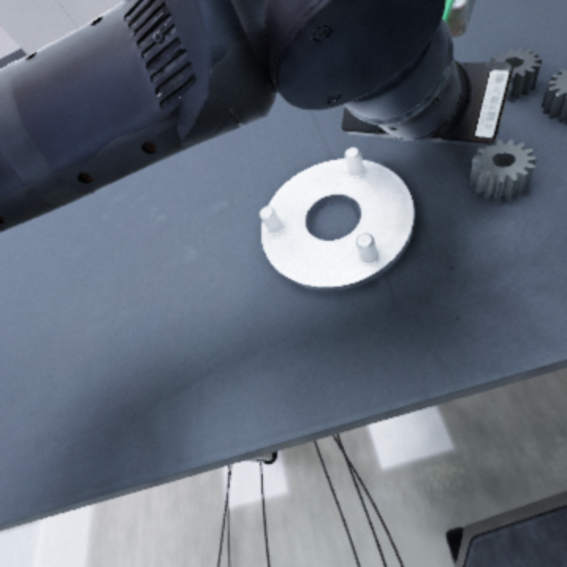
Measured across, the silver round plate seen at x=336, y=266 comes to 135 millimeters.
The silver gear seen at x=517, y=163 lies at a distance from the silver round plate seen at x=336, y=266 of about 155 millimeters.
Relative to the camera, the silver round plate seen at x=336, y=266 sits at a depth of 296 millimeters.
